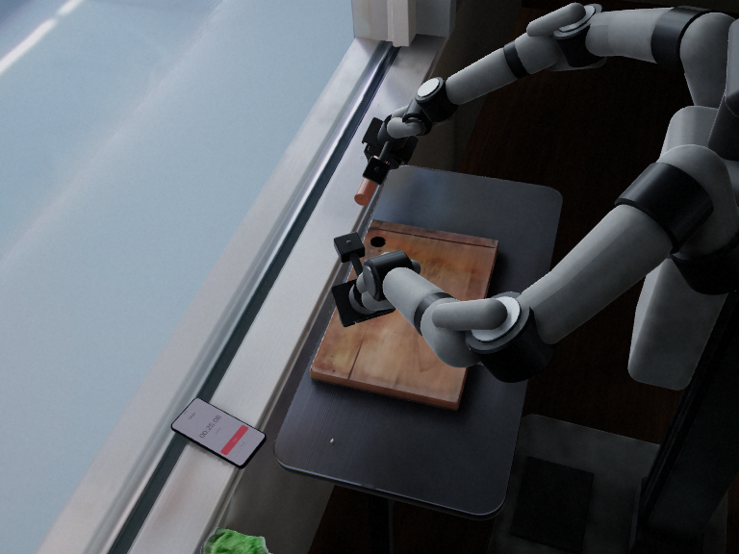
(1) Compute the depth of the smartphone @ (200,424) in camera coordinates. (in meters)
Solution: 1.35 meters
(2) Looking from the camera, how much further away is the spot at (614,336) than the spot at (685,459)? (in meters)
Solution: 0.91 meters
(3) What's the camera depth reading for the spot at (402,493)? (in meters)
Solution: 1.26 meters
